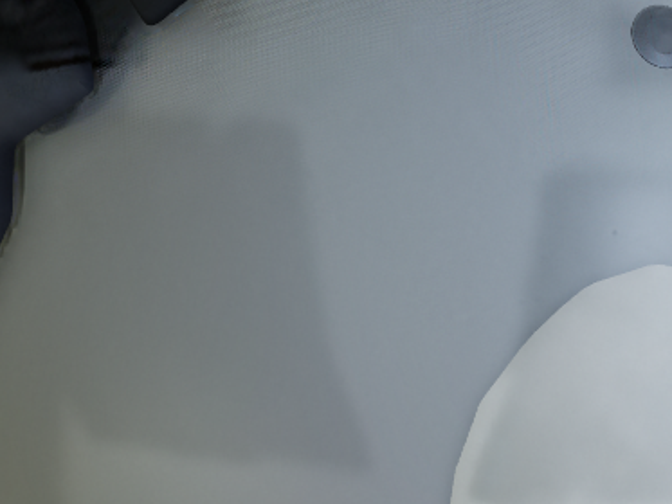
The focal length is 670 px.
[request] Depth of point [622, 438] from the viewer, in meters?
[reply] 0.209 meters.
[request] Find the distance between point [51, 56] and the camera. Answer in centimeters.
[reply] 23.1 centimeters.
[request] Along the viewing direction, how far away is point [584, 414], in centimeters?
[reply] 21.2 centimeters.
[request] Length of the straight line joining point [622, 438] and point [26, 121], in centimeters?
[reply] 24.5 centimeters.
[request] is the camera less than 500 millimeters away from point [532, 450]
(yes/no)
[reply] Yes.
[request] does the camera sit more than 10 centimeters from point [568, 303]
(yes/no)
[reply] Yes.
